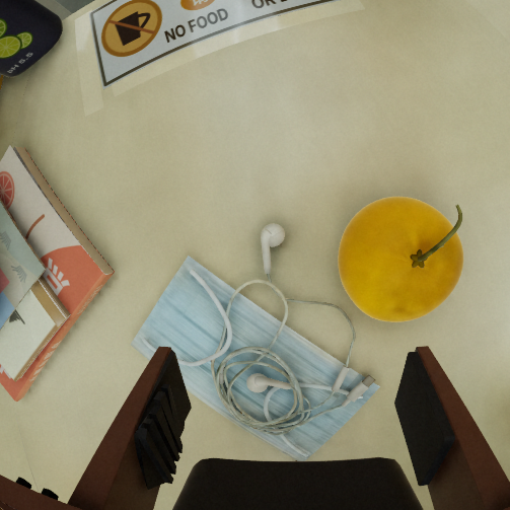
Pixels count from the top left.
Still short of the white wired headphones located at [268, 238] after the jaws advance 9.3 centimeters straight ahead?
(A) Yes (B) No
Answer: A
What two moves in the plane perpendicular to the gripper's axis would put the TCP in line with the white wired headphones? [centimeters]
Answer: 1.6 centimeters to the left and 0.5 centimeters up
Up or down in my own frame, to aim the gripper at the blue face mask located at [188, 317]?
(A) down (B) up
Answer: A
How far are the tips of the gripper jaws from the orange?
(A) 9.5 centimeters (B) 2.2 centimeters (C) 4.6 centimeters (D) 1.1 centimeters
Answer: A
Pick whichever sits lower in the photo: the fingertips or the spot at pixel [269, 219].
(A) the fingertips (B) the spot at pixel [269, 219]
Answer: A
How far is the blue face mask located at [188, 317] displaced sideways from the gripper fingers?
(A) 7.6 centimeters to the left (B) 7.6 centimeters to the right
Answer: A
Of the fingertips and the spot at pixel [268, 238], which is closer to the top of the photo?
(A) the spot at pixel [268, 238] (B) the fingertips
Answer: A
